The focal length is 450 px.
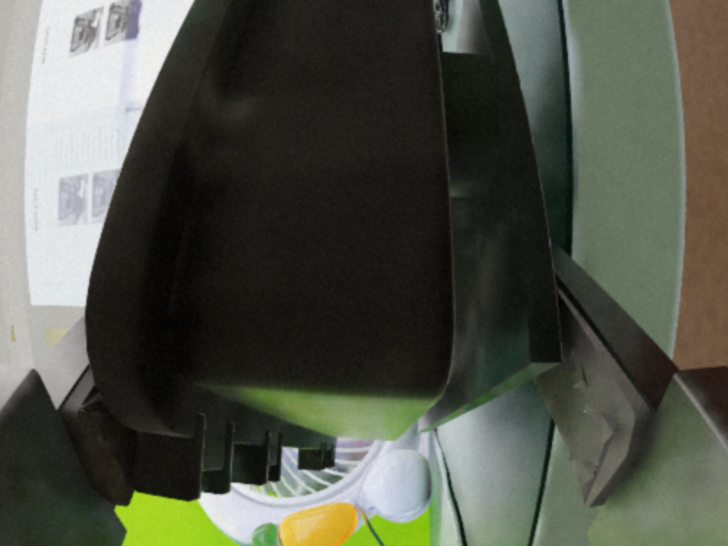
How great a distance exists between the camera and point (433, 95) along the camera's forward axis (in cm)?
4.8

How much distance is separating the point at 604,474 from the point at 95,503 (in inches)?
2.10

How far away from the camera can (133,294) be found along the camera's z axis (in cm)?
3.5

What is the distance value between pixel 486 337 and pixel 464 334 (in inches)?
0.78

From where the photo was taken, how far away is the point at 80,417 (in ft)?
0.114

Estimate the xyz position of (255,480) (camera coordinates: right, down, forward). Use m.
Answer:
(-0.019, 0.035, 0.070)

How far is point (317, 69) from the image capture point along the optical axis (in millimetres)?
51

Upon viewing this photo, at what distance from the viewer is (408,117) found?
4.7 cm

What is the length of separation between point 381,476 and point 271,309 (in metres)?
0.339

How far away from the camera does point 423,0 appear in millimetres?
56

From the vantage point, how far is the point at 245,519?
0.342 meters

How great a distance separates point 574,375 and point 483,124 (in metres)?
0.037

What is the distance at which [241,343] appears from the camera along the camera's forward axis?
0.040 m

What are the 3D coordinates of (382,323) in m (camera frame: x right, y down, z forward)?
(0.002, 0.004, 0.039)

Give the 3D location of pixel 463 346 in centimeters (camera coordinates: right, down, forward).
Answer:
(2.0, 1.5, 9.0)

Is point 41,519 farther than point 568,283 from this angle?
No

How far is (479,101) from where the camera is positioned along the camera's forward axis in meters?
0.063

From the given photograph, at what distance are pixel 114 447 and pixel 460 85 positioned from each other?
0.219 ft

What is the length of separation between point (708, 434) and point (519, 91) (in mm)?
53
